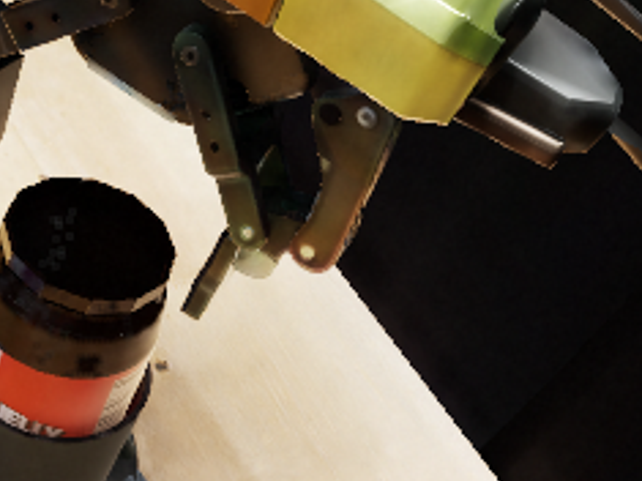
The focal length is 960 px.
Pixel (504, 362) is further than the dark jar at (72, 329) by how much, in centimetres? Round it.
47
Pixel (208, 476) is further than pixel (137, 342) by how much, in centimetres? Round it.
11
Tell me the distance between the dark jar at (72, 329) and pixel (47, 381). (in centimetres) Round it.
2
